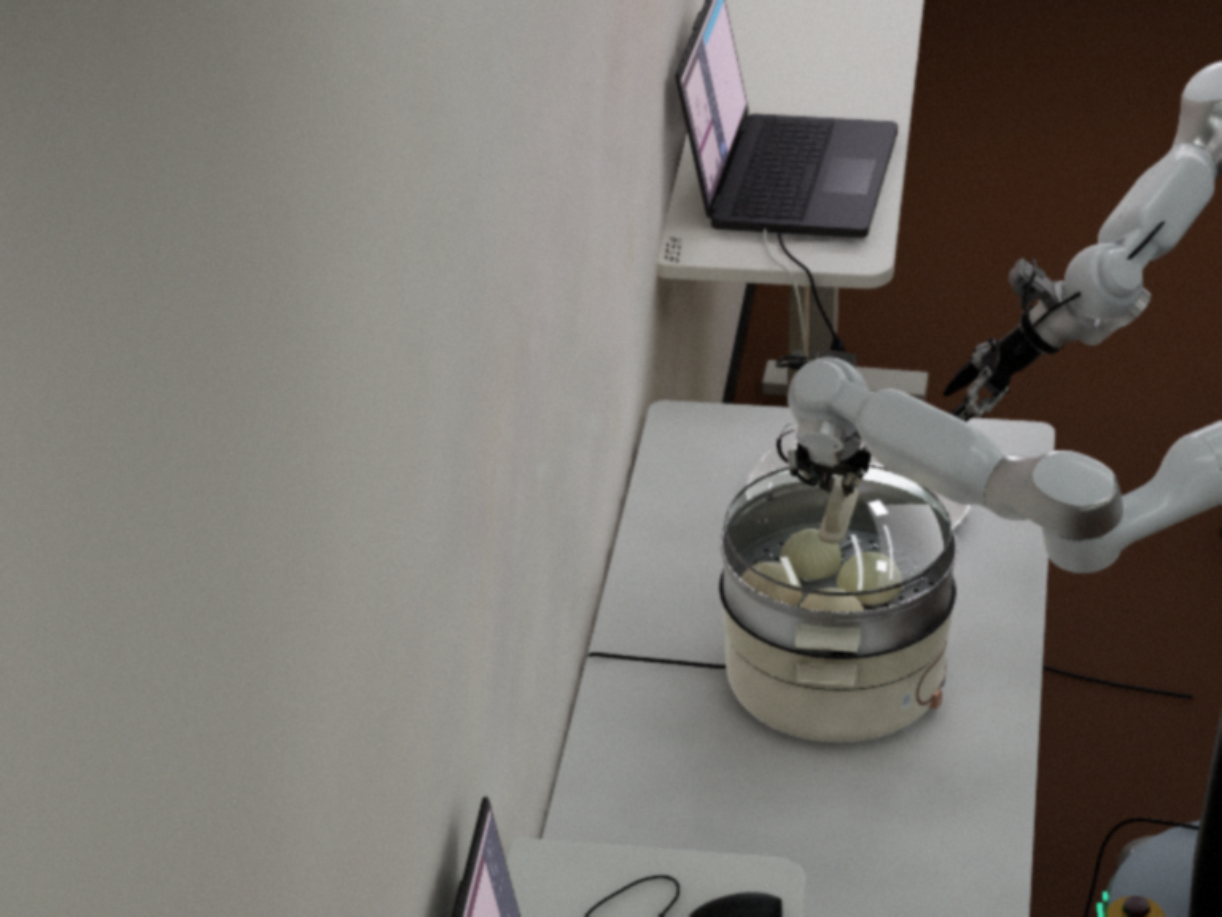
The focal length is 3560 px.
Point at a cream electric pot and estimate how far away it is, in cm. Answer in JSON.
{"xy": [923, 686], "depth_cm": 452.5}
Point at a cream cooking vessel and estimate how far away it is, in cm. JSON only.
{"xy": [750, 648], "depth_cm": 449.4}
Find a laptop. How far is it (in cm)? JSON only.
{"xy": [829, 159], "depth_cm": 545.8}
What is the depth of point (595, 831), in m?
4.391
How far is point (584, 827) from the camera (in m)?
4.399
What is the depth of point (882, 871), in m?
4.322
